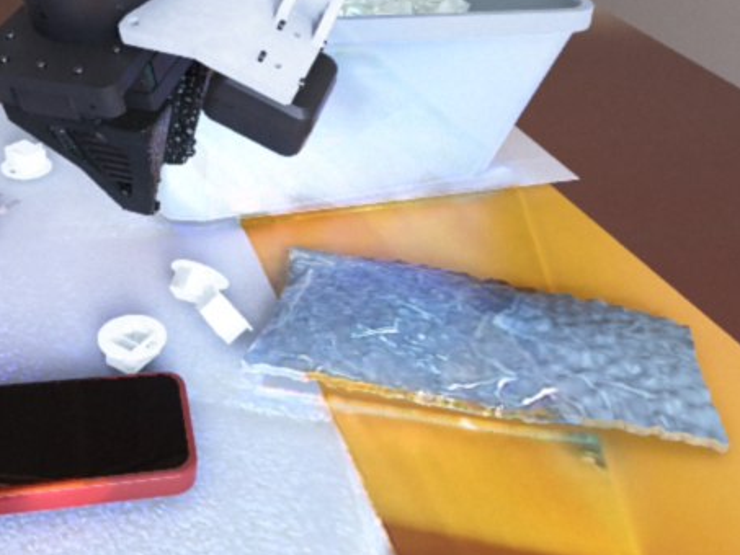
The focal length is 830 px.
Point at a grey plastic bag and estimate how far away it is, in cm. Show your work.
Location: (409, 327)
Endpoints: (274, 307), (707, 386)
Apparent size = √((707 − 274)² + (386 − 307)²) = 440 px
Actual size ≈ 22.0 cm
Distance from the camera = focal length × actual size / apparent size = 830 × 22.0 / 440 = 41.5 cm
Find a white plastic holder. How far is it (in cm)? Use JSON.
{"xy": [195, 279], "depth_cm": 44.2}
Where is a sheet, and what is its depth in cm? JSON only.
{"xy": [525, 167], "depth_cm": 62.6}
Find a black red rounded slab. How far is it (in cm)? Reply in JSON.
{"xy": [10, 433], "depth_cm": 34.6}
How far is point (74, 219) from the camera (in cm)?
51.8
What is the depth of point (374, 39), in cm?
47.0
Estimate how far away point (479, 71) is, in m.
0.524
